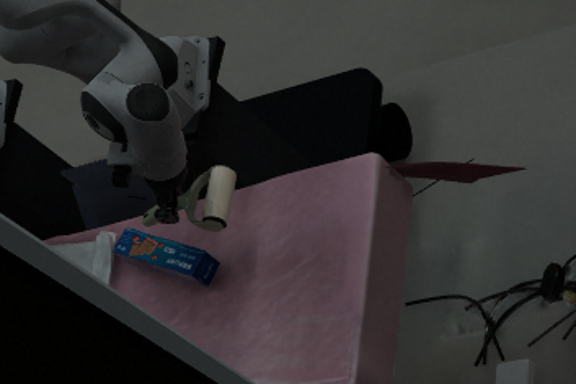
The distance from the camera to the blue box at column 185, row 258 comes out to 4.55 meters.
The paper roll at column 222, row 180 and the blue box at column 185, row 258 are 0.19 meters apart.
Side to side, the width of the blue box at column 185, row 258 is about 0.06 meters.
